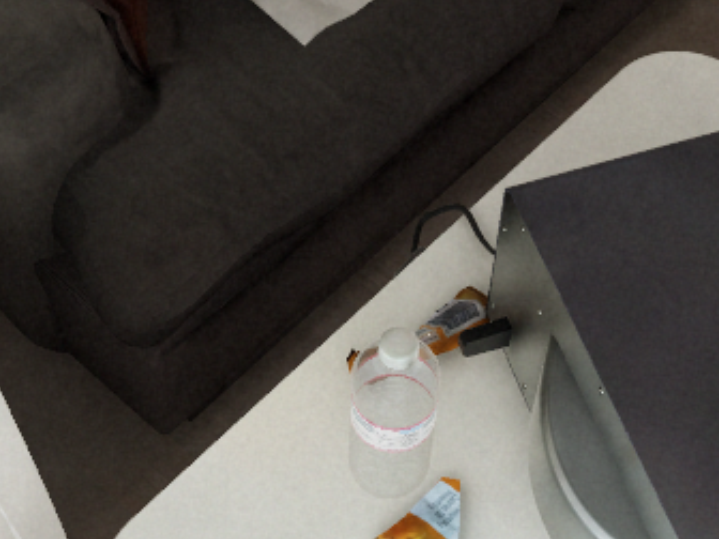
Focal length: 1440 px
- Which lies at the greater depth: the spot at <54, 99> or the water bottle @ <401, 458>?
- the spot at <54, 99>
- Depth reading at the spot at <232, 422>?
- around 2.01 m
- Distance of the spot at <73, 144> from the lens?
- around 1.67 m
